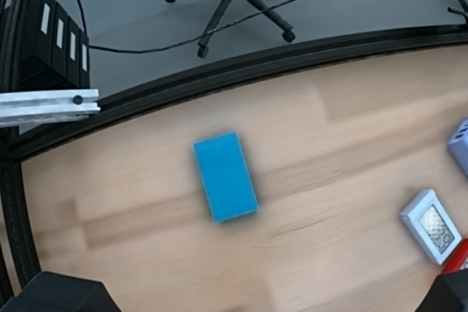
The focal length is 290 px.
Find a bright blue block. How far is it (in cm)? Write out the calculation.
Location: (227, 183)
Edges: (213, 137), (237, 216)
Apparent size = sqrt((237 - 213)^2 + (216 - 137)^2) = 83 px
Real size ≈ 6.0 cm
Depth = focal length * real size / apparent size = 290 * 6.0 / 83 = 21.0 cm
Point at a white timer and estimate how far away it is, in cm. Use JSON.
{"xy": [421, 221], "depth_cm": 21.7}
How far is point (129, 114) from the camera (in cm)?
21.8
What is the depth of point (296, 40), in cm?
117.0
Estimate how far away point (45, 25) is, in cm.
24.8
